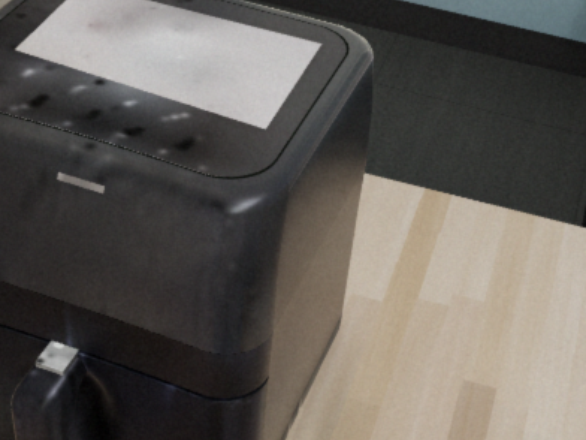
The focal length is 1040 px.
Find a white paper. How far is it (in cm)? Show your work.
Location: (178, 50)
Opposite edges: (42, 22), (294, 86)
Apparent size = sqrt((294 - 42)^2 + (86 - 22)^2) = 260 px
Real size: about 20.0 cm
Depth = focal length * real size / apparent size = 1040 * 20.0 / 260 = 80.0 cm
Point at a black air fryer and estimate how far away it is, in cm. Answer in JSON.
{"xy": [171, 274], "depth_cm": 67.8}
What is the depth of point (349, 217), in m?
0.88
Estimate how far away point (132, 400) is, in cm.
77.3
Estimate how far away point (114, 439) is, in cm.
81.5
